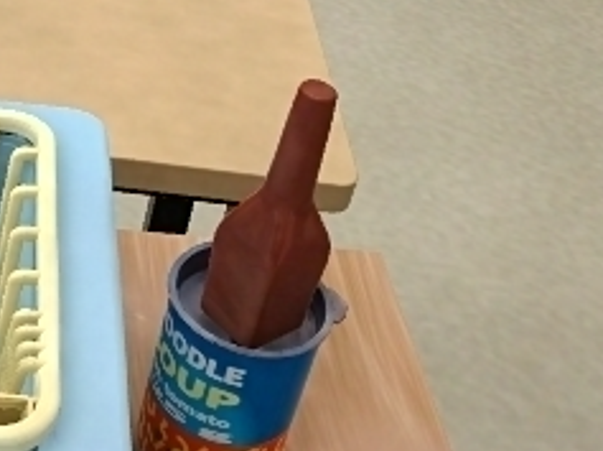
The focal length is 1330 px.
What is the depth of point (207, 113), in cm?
82.0
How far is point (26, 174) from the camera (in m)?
0.570
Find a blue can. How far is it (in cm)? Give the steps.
Location: (197, 416)
Endpoints: (148, 386), (289, 429)
Size in pixels = sqrt((289 - 148)^2 + (429 - 386)^2) = 147 px
Actual size ≈ 5.9 cm
Distance = focal length * actual size / size in pixels = 1330 * 5.9 / 147 = 53.4 cm
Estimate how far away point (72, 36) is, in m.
0.865
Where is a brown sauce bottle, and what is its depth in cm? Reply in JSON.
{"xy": [286, 228], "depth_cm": 48.1}
